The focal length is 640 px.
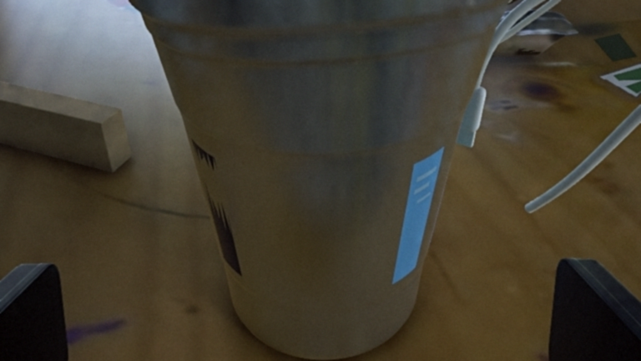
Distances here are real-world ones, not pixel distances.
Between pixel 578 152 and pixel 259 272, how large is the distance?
0.587 feet

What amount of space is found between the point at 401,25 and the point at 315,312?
0.089m

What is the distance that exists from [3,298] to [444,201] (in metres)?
0.193

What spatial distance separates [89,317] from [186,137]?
0.111 meters

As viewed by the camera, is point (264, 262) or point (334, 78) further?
point (264, 262)

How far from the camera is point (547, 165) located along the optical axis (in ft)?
0.926

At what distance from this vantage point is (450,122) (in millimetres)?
154

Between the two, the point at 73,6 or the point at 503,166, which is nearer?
the point at 503,166

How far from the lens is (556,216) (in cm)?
25.4

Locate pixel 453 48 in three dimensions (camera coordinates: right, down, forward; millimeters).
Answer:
(28, -28, 136)

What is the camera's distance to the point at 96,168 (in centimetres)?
28.3

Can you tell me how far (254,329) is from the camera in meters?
0.200

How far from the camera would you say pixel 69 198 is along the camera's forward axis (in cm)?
26.6

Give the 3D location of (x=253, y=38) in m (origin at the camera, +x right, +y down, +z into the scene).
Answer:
(-0.013, -0.027, 0.123)

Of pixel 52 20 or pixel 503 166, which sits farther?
pixel 52 20

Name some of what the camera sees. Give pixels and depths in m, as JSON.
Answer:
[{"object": "small wooden block", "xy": [73, 141], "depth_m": 0.278}]

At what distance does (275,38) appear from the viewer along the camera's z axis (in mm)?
122

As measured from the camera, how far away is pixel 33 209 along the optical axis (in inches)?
10.25
